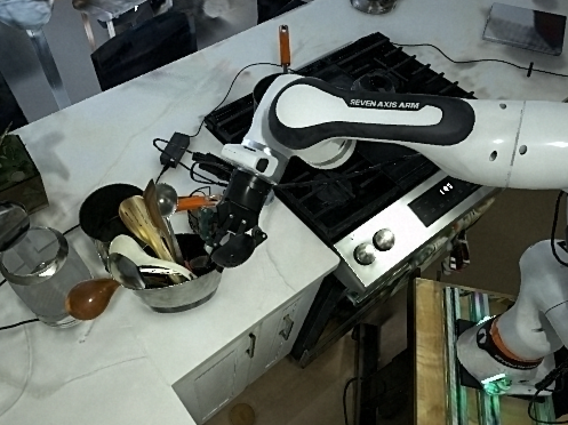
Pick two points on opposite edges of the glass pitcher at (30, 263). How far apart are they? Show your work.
Actual size ≈ 13.1 cm
Edge pixels: (8, 282), (64, 236)
Size in the image = √((64 - 8)² + (282 - 236)²) = 72 px
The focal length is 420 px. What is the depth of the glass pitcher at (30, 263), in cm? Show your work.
Distance from the camera = focal length · actual size / size in the image = 420 · 13.1 / 72 = 76.4 cm
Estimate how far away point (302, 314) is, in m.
1.312
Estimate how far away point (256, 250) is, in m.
1.045
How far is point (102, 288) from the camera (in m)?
0.783
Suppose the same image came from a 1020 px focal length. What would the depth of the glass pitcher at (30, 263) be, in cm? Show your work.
Distance from the camera = focal length · actual size / size in the image = 1020 · 13.1 / 72 = 185.6 cm
